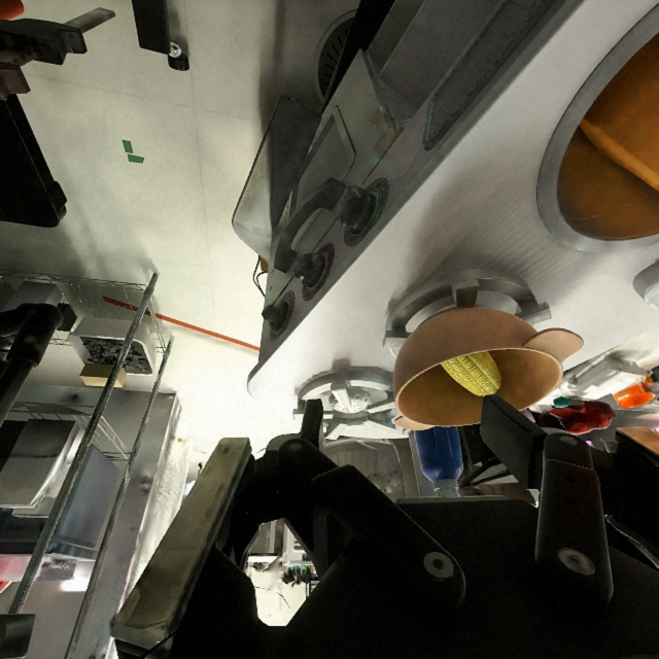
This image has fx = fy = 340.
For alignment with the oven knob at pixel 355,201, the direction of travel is left.
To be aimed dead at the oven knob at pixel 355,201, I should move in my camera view up.
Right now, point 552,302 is 8.7 inches from the gripper tips.
